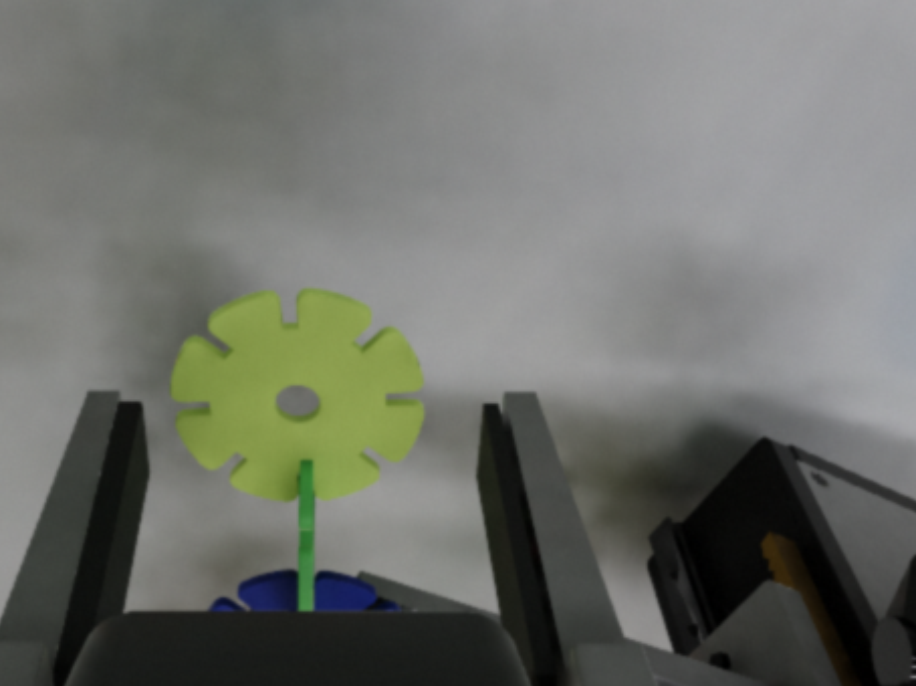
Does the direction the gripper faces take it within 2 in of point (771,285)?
no
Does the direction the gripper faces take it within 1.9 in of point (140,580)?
no
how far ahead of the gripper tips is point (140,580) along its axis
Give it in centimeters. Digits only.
5.1
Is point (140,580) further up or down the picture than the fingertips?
down
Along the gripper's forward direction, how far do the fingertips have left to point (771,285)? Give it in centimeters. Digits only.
9.4
